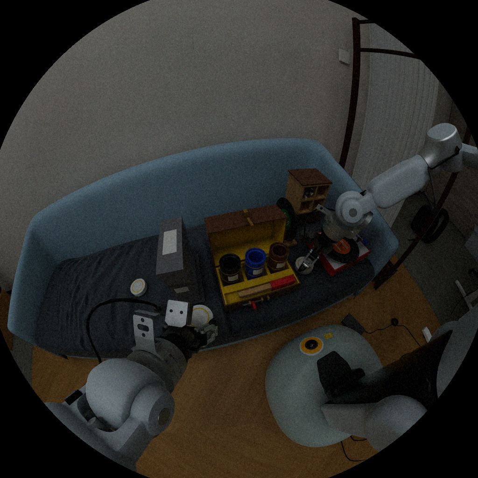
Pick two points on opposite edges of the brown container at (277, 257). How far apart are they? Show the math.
True size: about 6.3 cm
Edges: (267, 256), (287, 259)
Apparent size = sqrt((287 - 267)^2 + (259 - 256)^2) = 20 px
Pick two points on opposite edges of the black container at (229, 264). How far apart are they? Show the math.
True size: about 9.8 cm
Edges: (228, 253), (233, 283)
Apparent size = sqrt((233 - 228)^2 + (283 - 253)^2) = 30 px
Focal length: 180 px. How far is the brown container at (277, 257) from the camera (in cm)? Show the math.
Depth = focal length * true size / apparent size = 180 * 6.3 / 20 = 56.7 cm
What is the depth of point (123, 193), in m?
0.698
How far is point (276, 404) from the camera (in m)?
0.436
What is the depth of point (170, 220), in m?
0.524
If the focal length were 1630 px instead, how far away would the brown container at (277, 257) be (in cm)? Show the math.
Depth = focal length * true size / apparent size = 1630 * 6.3 / 20 = 513.5 cm
